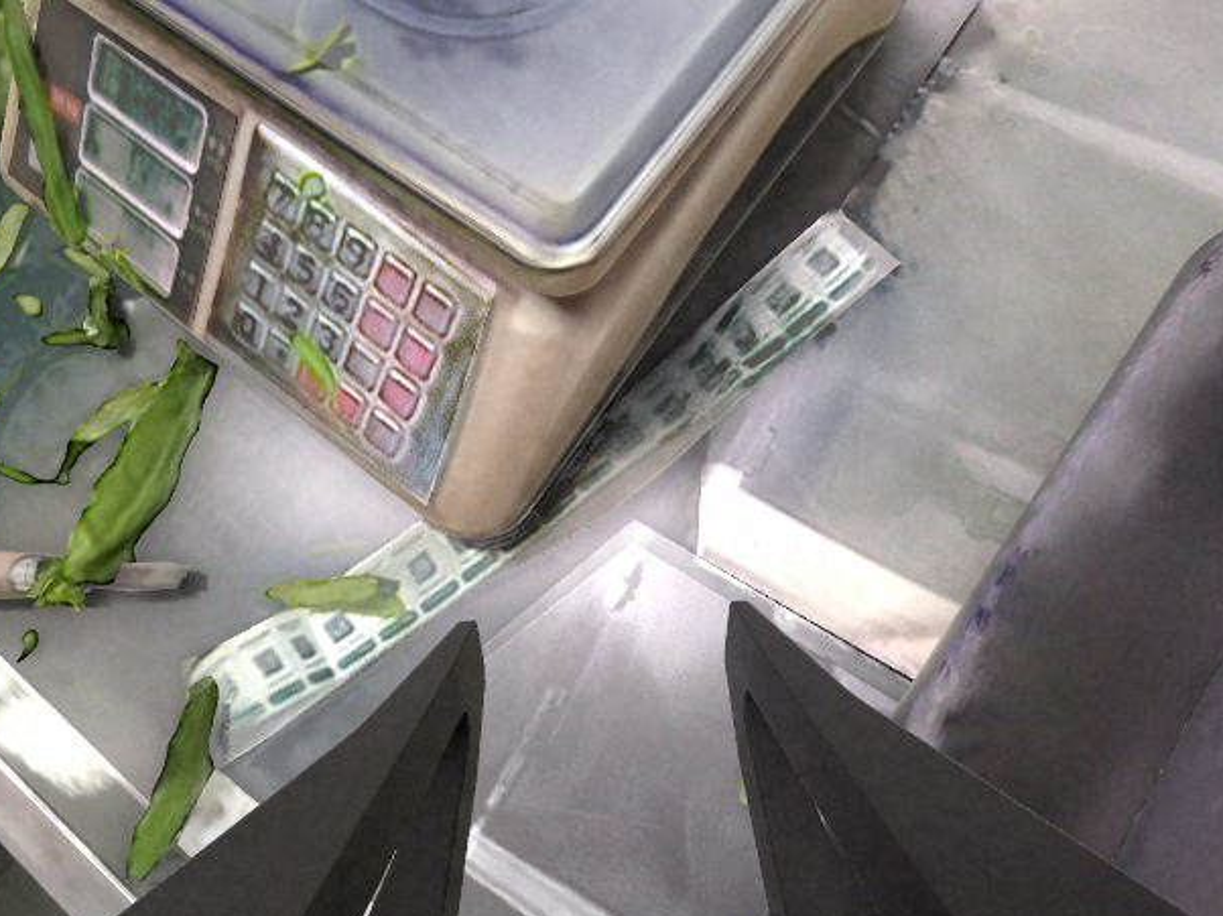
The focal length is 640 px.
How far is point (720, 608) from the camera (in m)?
0.272
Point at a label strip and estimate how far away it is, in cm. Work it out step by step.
Location: (592, 480)
Edge pixels: (215, 713), (881, 247)
Span in the image = sqrt((881 - 215)^2 + (713 - 247)^2) = 813 px
Physical span: about 36.2 cm
Distance = focal length * physical span / span in the image = 640 * 36.2 / 813 = 28.5 cm
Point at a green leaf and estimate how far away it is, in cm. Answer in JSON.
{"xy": [15, 27], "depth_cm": 29.1}
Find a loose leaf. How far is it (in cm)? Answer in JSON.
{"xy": [80, 334], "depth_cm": 31.7}
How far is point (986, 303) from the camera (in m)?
0.282
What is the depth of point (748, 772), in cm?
9.9
